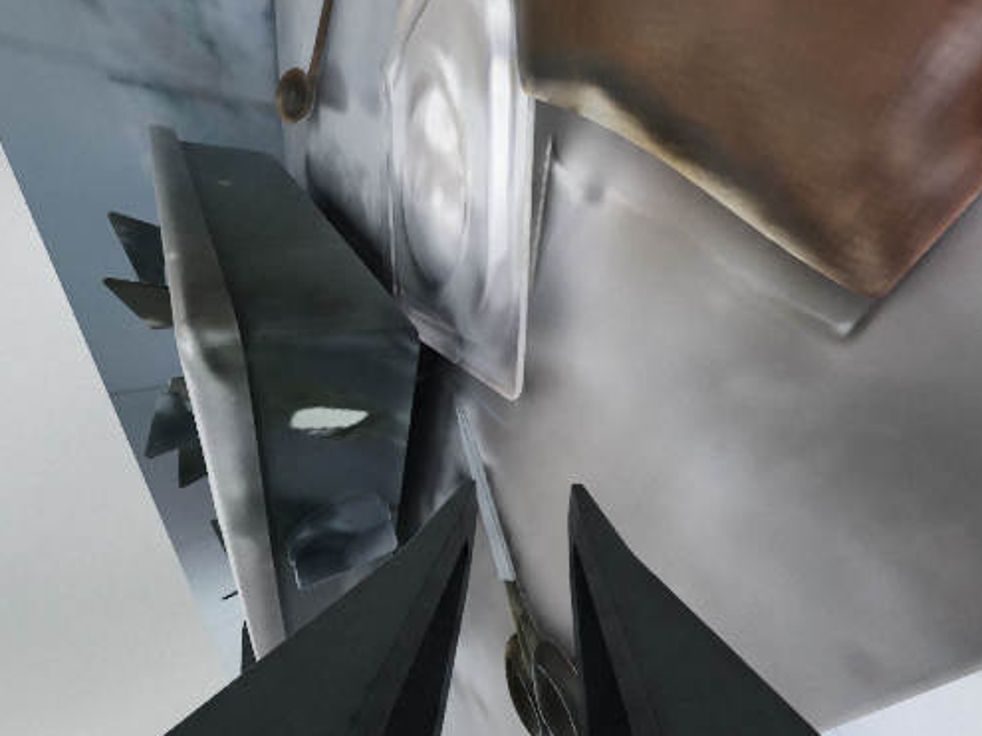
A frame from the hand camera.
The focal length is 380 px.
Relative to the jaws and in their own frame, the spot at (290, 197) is 195 mm left, 70 mm up and 246 mm forward.
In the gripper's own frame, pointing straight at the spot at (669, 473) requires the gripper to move down.
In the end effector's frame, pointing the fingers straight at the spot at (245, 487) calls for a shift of 140 mm left and 54 mm down.
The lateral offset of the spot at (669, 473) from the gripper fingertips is 50 mm right.
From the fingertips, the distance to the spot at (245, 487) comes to 161 mm.
